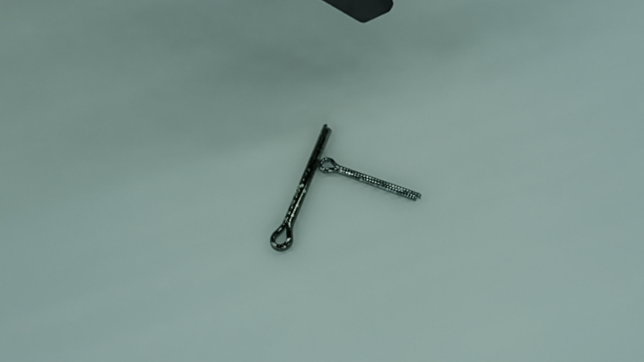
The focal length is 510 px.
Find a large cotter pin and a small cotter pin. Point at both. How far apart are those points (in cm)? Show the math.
Large cotter pin: at (308, 168), depth ≈ 19.6 cm
Small cotter pin: at (336, 168), depth ≈ 19.6 cm
Offset across the image ≈ 1.1 cm
Depth offset = 19.6 - 19.6 = 0.0 cm
Total distance = √(offset across the image² + depth offset²) = √(1.1² + 0.0²) = 1.1 cm
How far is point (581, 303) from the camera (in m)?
0.164
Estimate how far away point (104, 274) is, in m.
0.187
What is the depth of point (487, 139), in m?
0.199
